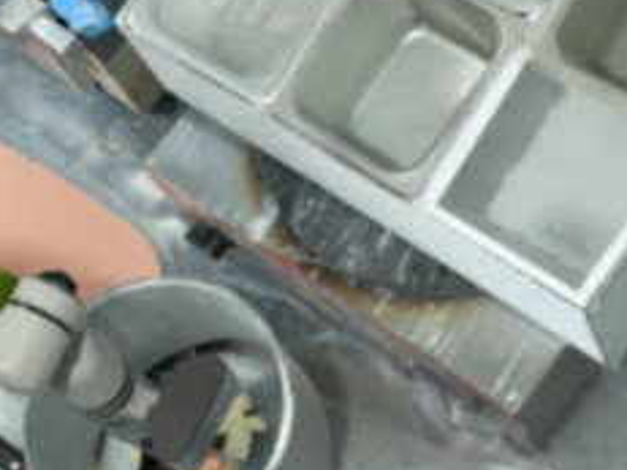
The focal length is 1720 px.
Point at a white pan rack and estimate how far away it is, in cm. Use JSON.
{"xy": [557, 207], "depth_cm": 148.3}
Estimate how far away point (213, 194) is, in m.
1.604
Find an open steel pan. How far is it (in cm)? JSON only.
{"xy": [614, 9], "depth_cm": 144.5}
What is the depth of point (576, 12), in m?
1.390
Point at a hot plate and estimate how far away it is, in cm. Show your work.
Location: (283, 221)
Edge pixels: (150, 154), (561, 413)
Size in the image = √((561 − 150)² + (413 − 154)²) = 486 px
Real size ≈ 45.1 cm
Distance = focal length × real size / size in the image = 1720 × 45.1 / 486 = 159.6 cm
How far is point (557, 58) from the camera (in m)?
1.369
